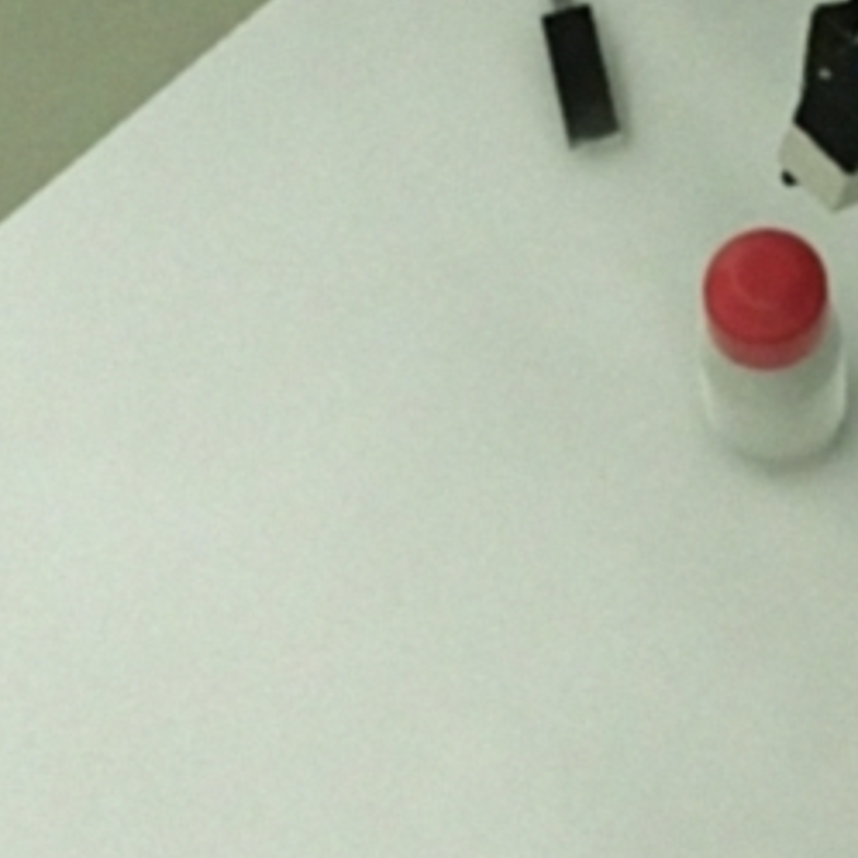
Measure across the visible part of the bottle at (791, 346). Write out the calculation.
Real size: about 5.9 cm
Opposite edges: (696, 346), (844, 346)
Size in pixels = 844 - 696 = 148 px
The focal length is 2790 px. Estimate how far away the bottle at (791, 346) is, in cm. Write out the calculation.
Depth = focal length * real size / size in pixels = 2790 * 5.9 / 148 = 111.2 cm
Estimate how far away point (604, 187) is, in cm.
127.3
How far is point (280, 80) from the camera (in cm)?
132.0
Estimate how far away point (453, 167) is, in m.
1.291
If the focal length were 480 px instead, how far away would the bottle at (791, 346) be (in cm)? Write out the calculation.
Depth = focal length * real size / size in pixels = 480 * 5.9 / 148 = 19.1 cm
